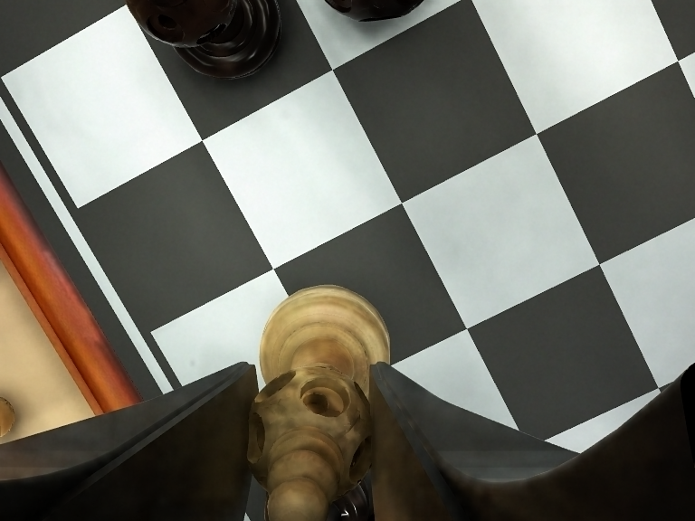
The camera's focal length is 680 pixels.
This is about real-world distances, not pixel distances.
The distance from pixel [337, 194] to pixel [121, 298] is 0.07 m.
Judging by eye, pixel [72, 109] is 0.18 m from the camera.
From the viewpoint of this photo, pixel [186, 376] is 0.19 m away.
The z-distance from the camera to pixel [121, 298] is 0.19 m.
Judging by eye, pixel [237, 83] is 0.18 m from the camera.
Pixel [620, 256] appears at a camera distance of 0.18 m.
